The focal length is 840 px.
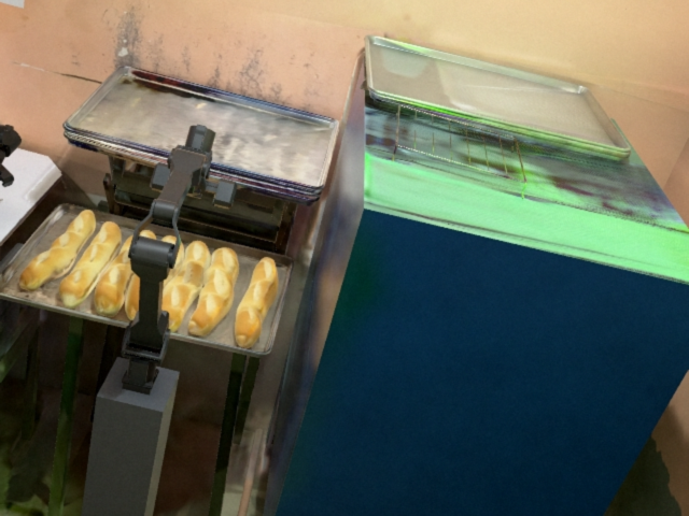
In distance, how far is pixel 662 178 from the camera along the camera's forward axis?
2530 mm

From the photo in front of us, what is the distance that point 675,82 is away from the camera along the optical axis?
238.1 centimetres

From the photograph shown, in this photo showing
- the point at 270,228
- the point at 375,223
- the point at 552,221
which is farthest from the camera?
the point at 270,228

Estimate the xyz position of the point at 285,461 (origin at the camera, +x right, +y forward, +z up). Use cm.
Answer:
(-13.8, 197.2, -48.1)

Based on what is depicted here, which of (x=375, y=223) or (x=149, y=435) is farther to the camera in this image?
(x=149, y=435)

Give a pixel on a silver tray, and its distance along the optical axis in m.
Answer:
(573, 120), 2.155 m

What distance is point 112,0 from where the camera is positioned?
235.0 centimetres

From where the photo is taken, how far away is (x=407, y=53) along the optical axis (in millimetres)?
2316

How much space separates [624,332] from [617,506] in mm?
965

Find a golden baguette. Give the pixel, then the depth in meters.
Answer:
[221,263], 2.154 meters

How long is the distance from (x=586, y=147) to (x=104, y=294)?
1.19 m

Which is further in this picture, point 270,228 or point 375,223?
point 270,228

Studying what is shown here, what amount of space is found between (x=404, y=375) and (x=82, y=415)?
1598mm

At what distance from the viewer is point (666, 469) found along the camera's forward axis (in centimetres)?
217.0

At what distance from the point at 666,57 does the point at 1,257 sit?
2136 millimetres

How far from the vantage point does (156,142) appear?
2154 millimetres

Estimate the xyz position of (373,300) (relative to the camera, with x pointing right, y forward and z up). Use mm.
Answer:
(55, 1625, -83)

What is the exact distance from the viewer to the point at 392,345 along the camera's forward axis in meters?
1.68

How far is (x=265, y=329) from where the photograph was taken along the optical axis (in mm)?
2065
